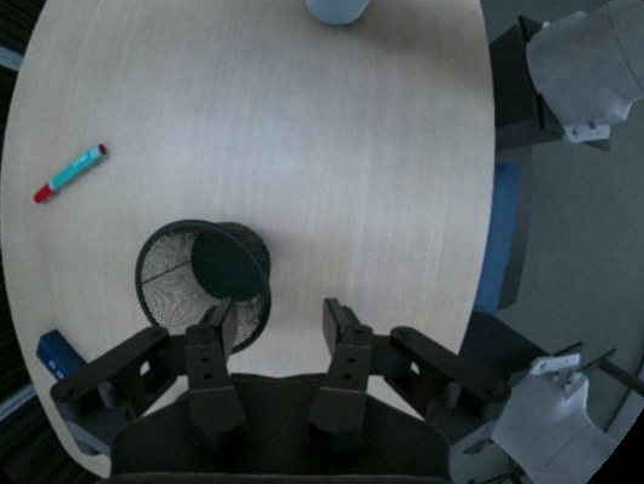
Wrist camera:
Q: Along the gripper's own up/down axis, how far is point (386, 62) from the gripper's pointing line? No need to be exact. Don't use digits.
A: up: twenty centimetres
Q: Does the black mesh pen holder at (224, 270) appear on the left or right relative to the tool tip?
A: left
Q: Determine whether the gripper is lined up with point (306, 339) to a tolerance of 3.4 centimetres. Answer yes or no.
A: no
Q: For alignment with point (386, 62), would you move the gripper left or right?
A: right
